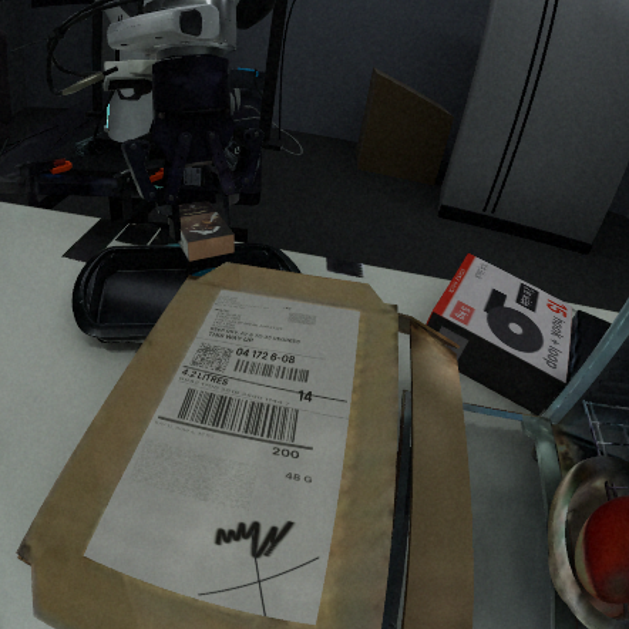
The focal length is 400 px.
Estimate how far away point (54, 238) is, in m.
0.51
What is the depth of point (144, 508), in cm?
15.2
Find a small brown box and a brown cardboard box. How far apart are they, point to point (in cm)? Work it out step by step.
Small brown box: at (205, 225), depth ≈ 38.9 cm
Brown cardboard box: at (228, 498), depth ≈ 16.1 cm
Gap across the image ≈ 15.3 cm
Depth gap = 38.9 - 16.1 = 22.8 cm
Distance = sqrt(gap across the image^2 + depth gap^2) = sqrt(15.3^2 + 22.8^2) = 27.5 cm
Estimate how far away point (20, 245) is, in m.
0.48
